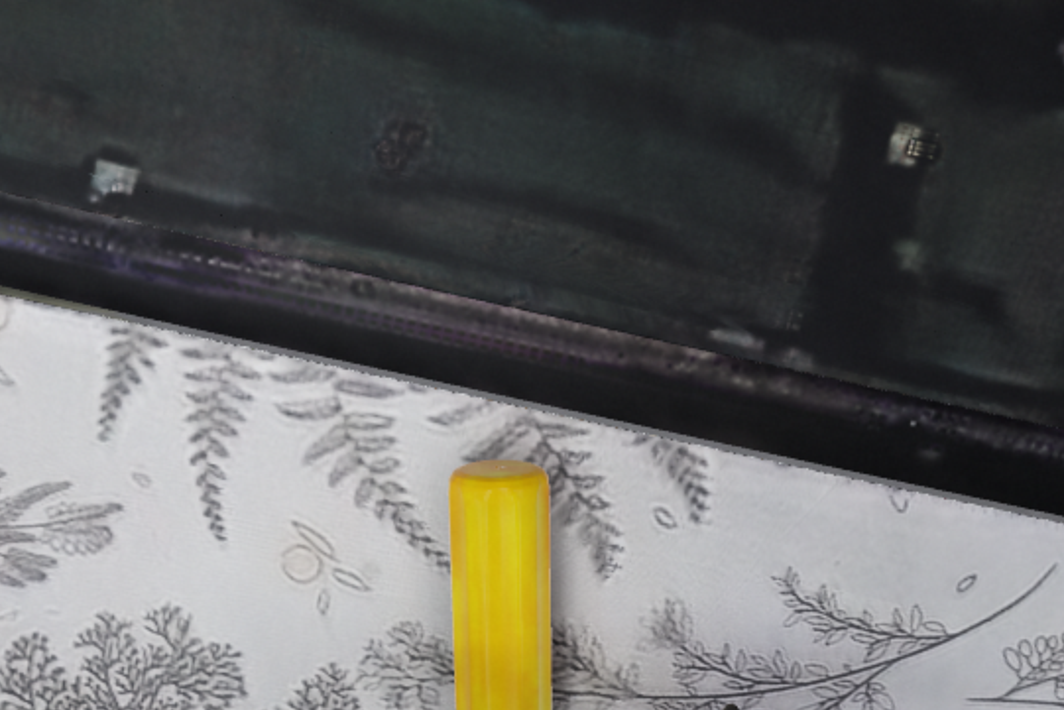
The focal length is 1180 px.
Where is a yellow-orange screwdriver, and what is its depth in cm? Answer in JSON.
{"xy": [504, 579], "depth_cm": 20.4}
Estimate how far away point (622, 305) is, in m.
0.216
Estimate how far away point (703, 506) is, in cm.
22.0
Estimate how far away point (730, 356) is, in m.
0.226
